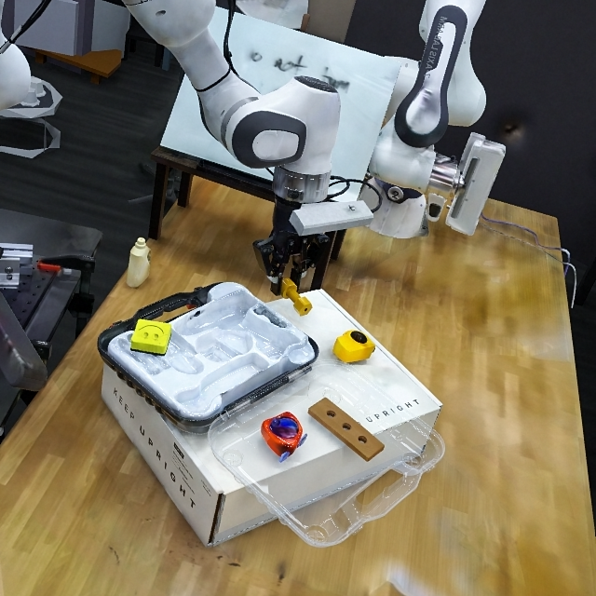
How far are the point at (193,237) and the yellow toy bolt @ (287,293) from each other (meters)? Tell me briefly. Somewhere around 0.45 m.
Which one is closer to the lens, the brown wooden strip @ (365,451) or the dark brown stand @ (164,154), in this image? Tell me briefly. The brown wooden strip, it seems.
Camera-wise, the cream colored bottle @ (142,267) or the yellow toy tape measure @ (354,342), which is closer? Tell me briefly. Pretty sure it's the yellow toy tape measure.
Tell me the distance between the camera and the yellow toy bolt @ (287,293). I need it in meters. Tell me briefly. Looks like 1.39 m.
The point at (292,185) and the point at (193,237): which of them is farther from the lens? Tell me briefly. The point at (193,237), it's more distant.
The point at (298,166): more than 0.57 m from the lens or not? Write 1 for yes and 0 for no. 1
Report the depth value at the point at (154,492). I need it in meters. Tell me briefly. The depth is 1.21 m.
